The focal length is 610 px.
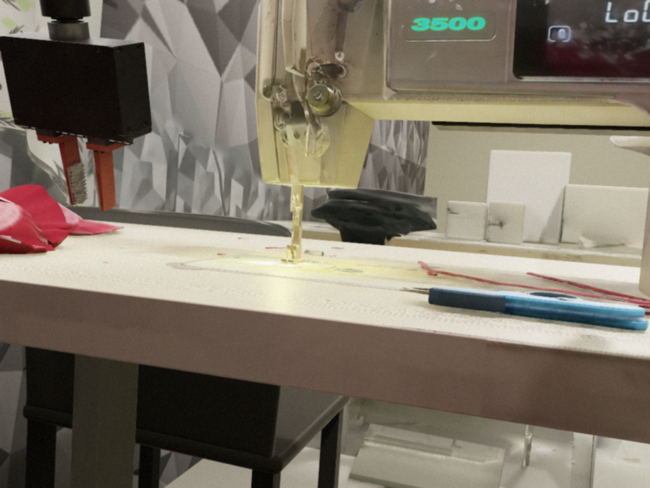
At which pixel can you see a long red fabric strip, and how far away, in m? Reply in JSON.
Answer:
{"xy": [426, 267], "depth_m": 0.525}

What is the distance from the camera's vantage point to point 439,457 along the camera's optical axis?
1885 millimetres

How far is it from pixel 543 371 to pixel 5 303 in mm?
281

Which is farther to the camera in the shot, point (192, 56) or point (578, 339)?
point (192, 56)

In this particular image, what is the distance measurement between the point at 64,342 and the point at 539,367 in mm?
241

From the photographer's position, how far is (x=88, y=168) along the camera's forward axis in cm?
125.7

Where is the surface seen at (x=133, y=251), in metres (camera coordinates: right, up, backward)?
(-0.165, -0.007, -0.522)

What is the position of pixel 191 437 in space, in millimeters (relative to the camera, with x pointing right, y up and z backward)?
(-211, -306, -959)

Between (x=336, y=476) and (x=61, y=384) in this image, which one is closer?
(x=61, y=384)

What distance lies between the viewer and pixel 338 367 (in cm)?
28.5

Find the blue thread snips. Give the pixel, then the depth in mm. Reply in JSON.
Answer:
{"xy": [585, 312], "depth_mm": 304}

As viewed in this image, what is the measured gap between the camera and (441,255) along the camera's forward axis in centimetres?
71.8

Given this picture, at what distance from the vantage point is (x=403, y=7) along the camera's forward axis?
42.3 cm

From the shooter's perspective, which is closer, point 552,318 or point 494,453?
point 552,318

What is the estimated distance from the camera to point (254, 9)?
196.8cm

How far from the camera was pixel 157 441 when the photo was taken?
3.247ft

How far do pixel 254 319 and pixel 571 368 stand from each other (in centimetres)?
14.4

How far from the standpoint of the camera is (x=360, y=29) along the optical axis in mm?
439

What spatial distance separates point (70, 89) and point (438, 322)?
45.0cm
